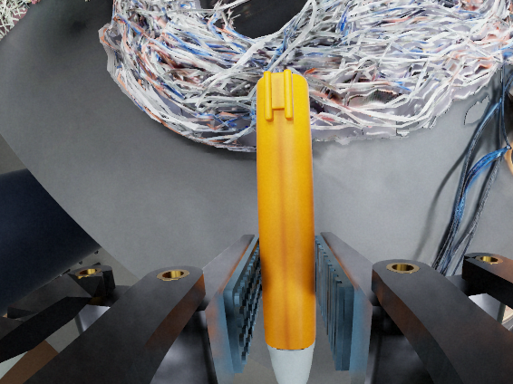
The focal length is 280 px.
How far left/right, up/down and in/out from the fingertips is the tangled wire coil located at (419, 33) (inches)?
To get to the tangled wire coil located at (419, 33): 2.9 in right, 4.8 in up and 1.1 in forward.
